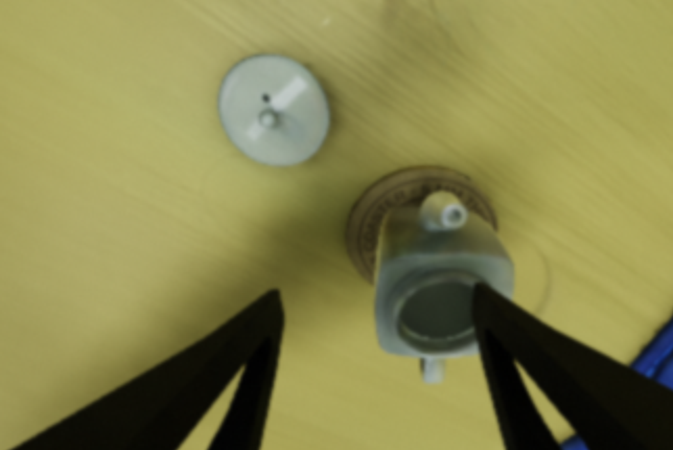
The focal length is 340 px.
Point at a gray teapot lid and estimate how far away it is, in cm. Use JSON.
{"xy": [293, 118], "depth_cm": 16.5}
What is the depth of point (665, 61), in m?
0.171
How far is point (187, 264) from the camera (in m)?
0.223
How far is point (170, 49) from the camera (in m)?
0.166
